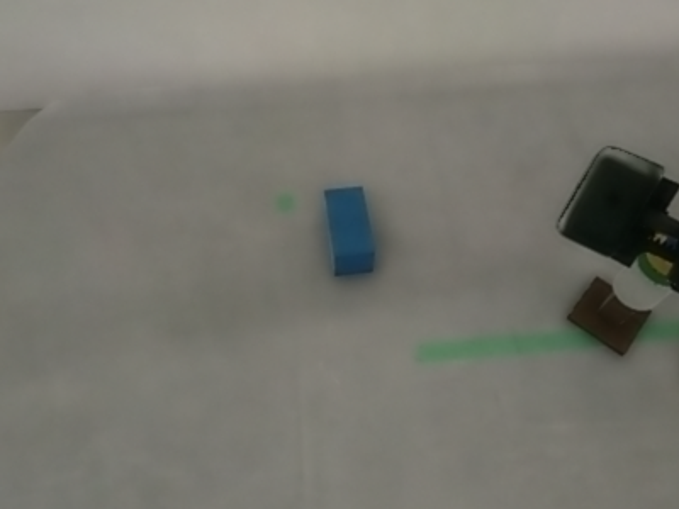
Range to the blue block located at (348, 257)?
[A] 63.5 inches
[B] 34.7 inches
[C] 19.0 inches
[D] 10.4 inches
C
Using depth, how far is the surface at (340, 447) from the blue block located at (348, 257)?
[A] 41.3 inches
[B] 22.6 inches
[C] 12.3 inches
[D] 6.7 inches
D
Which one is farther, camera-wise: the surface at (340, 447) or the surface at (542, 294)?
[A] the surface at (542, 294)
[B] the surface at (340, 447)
A
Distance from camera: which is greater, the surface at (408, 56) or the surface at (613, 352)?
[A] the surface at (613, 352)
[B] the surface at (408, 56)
B
